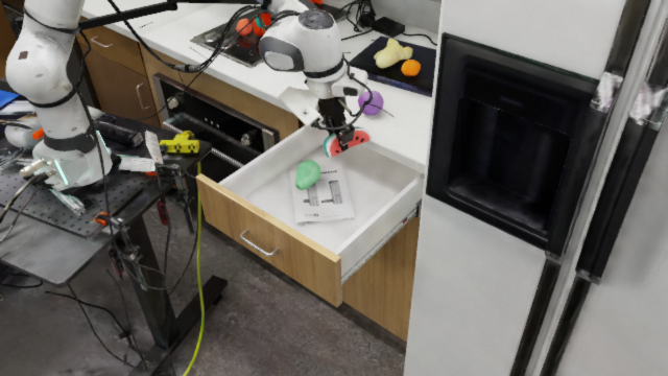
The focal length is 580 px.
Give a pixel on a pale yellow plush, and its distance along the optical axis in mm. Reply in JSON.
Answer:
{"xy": [391, 51], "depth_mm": 1666}

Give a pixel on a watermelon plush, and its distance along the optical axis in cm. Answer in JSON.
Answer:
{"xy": [330, 141], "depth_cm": 138.5}

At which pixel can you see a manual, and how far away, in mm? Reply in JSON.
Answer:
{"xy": [325, 200], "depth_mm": 1536}

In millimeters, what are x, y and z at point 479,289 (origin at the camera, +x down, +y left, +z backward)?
(219, -313, -1249)

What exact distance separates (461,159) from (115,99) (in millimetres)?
1756

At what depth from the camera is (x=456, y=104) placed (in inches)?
40.62

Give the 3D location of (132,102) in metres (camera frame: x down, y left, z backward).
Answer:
(-0.341, 0.809, -2.326)

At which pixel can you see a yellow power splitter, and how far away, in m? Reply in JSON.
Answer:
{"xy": [185, 145], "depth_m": 1.638}

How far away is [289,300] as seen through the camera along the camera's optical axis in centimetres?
219.5

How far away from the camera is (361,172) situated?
63.93 inches

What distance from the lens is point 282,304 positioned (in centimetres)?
218.1

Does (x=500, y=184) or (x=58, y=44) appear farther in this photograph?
(x=58, y=44)

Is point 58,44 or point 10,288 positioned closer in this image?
point 58,44

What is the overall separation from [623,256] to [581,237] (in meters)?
0.076

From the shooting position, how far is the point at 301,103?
4.133 ft

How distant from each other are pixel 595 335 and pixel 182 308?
1.526m

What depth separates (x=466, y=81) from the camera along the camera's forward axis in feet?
3.260

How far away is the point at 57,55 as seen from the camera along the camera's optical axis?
4.223ft

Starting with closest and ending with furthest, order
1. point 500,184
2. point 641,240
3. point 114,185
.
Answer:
1. point 641,240
2. point 500,184
3. point 114,185

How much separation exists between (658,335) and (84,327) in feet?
6.139

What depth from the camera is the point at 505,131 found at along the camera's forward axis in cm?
106.3
